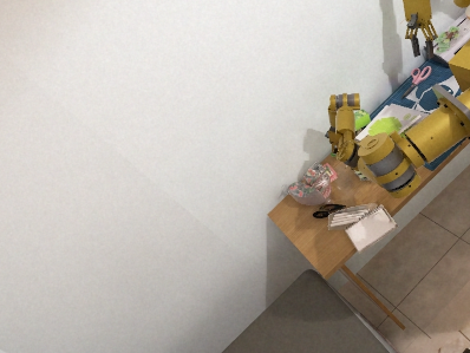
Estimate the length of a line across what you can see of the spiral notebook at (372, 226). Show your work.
Physical size ≈ 16.5 cm
Edges: (352, 241), (389, 215)
Apparent size = √((389 − 352)² + (241 − 215)²) = 45 px
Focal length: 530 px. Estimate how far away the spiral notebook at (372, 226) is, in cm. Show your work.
Distance from the camera = focal length × physical size ÷ apparent size = 530 × 16.5 ÷ 45 = 194.3 cm
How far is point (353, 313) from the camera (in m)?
1.869
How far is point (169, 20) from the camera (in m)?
1.813
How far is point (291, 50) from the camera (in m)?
2.047
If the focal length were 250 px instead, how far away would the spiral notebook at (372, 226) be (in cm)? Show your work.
Distance from the camera = focal length × physical size ÷ apparent size = 250 × 16.5 ÷ 45 = 91.7 cm
